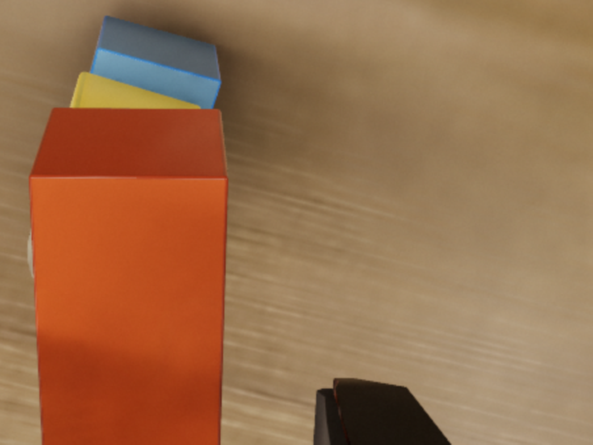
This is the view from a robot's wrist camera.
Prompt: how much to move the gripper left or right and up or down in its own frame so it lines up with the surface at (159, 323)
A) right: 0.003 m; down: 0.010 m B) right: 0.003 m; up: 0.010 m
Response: B)

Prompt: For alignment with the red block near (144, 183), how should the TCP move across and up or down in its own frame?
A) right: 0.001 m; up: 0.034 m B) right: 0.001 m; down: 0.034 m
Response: A)

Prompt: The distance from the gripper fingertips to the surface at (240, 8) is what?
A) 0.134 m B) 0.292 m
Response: A)

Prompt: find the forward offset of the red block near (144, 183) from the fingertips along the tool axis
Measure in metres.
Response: 0.009 m

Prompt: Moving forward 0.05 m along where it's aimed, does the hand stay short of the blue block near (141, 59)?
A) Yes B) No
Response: A)

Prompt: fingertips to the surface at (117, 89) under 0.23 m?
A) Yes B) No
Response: A)

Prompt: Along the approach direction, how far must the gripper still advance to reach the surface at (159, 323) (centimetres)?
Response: 1.0 cm

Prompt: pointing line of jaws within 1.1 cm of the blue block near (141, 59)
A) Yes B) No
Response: B)

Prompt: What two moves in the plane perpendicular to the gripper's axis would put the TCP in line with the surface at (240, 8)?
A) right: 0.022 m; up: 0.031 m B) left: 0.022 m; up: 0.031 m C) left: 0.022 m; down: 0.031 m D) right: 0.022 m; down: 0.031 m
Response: A)

